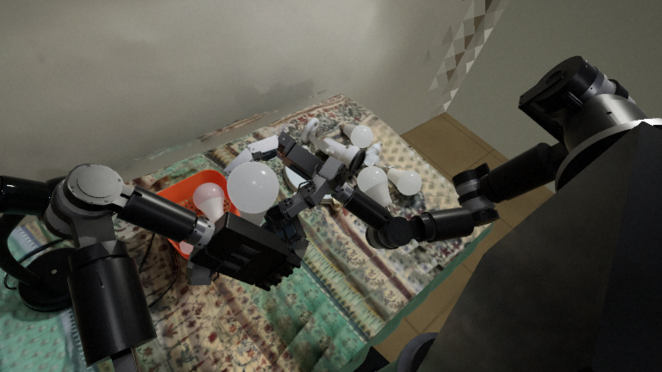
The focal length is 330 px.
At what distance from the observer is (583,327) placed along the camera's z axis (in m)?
0.17

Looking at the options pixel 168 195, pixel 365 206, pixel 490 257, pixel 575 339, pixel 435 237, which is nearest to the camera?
pixel 575 339

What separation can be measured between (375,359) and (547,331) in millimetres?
1280

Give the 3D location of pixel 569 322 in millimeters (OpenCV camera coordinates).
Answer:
(138, 79, 189)

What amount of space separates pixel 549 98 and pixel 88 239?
2.367 ft

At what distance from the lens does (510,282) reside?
321 mm

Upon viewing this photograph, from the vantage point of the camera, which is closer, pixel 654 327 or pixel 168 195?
pixel 654 327

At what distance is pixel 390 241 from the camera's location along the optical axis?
67.4cm

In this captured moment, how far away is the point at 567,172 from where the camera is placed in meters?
0.42

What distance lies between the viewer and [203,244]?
48.8 centimetres

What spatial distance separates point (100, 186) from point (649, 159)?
1.906 feet

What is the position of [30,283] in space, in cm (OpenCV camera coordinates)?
(-67.5, 22.0, 73.1)

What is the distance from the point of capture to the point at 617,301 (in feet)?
0.58

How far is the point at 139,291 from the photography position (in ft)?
1.33

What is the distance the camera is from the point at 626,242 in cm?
20.5

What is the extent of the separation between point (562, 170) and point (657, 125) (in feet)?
0.33

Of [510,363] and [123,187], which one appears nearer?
[510,363]
